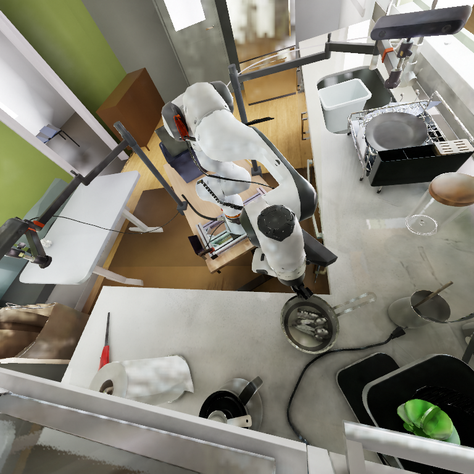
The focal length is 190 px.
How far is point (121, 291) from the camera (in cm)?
97.9
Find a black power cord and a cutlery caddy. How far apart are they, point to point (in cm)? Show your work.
Black power cord: at (395, 334), depth: about 56.8 cm
Cutlery caddy: at (455, 152), depth: about 65.3 cm
Offset in the image plane: about 64.4 cm
Depth offset = 65.3 - 56.8 = 8.5 cm
Straight-line distance = sqrt(offset in the image plane^2 + depth offset^2) = sqrt(64.4^2 + 8.5^2) = 65.0 cm
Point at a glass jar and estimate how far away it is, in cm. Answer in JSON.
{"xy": [429, 217], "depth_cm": 65.0}
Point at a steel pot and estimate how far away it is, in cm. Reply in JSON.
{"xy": [287, 310], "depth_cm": 71.2}
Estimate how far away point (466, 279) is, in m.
0.627
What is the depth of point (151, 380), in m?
0.541
